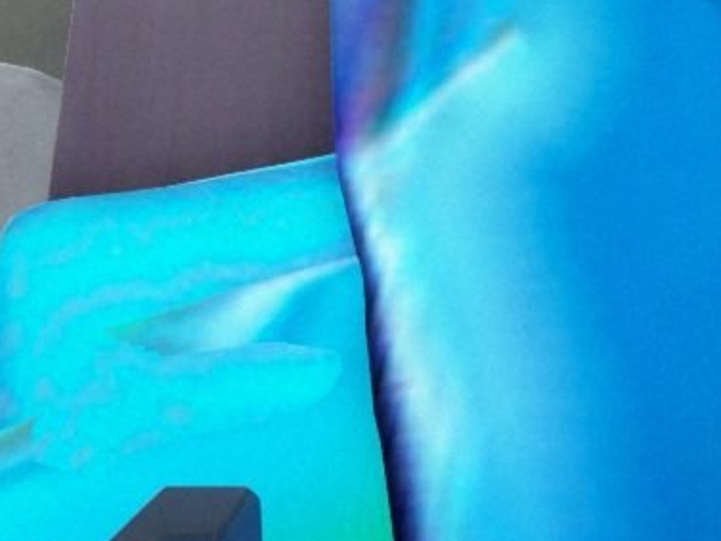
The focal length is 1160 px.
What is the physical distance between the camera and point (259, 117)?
215 millimetres

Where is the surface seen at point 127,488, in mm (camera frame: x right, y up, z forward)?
(-31, -29, 155)

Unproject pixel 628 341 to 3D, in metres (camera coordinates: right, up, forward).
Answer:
(0.037, -0.010, 0.160)

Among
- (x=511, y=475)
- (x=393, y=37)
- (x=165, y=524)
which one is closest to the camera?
(x=165, y=524)

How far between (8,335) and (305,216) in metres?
0.045

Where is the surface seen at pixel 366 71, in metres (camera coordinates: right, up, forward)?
(0.001, 0.031, 0.181)

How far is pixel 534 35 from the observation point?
0.585 feet

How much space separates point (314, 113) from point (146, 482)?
0.282 ft

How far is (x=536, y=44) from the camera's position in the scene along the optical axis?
178 mm

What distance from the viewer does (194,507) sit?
0.311 ft

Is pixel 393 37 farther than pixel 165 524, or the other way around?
pixel 393 37

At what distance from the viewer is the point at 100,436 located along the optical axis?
0.159m

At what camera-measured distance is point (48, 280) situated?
0.549 feet

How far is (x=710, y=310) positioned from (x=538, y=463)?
0.113 feet

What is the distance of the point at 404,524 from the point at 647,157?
0.215 feet

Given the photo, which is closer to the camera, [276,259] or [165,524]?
[165,524]

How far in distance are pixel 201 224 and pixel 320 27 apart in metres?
0.067

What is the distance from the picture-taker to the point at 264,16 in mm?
224

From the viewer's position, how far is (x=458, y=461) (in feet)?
0.503

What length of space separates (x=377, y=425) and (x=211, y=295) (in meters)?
0.031

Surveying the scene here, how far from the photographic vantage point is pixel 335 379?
0.165 metres

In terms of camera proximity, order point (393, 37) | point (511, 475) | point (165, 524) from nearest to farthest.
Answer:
1. point (165, 524)
2. point (511, 475)
3. point (393, 37)
